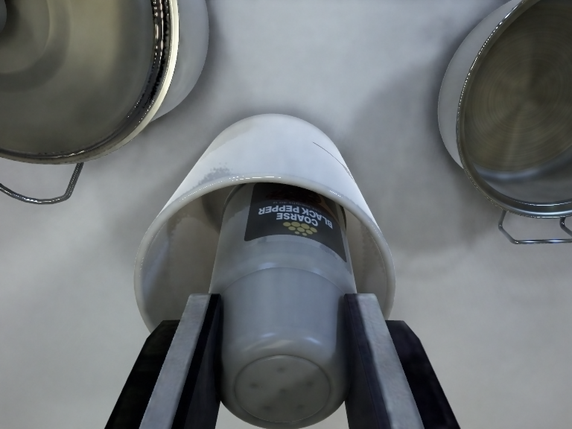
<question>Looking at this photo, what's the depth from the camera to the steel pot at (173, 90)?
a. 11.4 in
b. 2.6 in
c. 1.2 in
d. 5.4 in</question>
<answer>d</answer>
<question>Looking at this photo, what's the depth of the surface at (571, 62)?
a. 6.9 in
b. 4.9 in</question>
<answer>a</answer>
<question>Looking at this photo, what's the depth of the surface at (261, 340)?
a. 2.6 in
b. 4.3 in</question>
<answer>a</answer>
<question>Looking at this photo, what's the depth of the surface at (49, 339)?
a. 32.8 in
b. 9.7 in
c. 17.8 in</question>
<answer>b</answer>
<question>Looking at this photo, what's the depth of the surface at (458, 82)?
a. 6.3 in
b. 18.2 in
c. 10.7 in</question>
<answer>a</answer>
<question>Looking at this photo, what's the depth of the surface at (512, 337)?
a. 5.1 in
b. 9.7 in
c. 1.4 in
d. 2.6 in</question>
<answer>b</answer>
